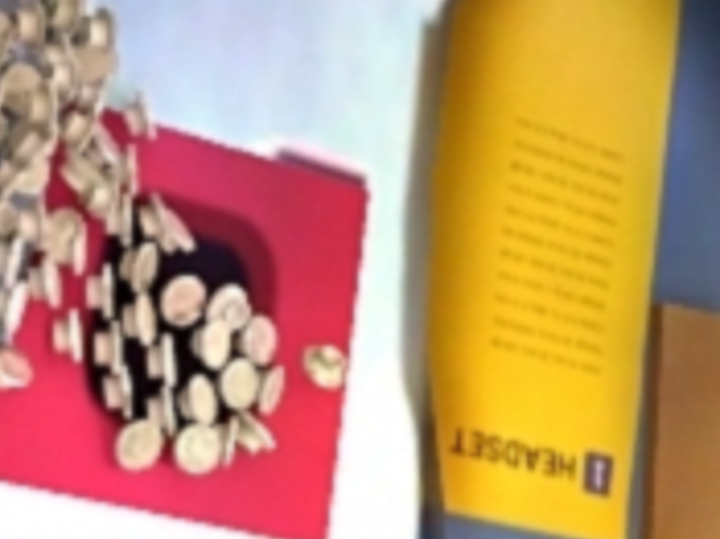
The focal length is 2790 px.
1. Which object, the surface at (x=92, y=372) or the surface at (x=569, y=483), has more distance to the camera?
Checking the surface at (x=92, y=372) against the surface at (x=569, y=483), the farther from the camera turns out to be the surface at (x=569, y=483).
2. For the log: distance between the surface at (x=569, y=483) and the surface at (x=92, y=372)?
The direct distance between the surface at (x=569, y=483) and the surface at (x=92, y=372) works out to 15.0 centimetres.
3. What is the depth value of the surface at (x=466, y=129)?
Measured from the camera, the surface at (x=466, y=129) is 68.1 centimetres away.
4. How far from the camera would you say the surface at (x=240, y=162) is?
The z-distance from the camera to the surface at (x=240, y=162) is 63.2 centimetres.
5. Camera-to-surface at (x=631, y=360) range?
Seen from the camera, the surface at (x=631, y=360) lies at a depth of 71.8 centimetres.
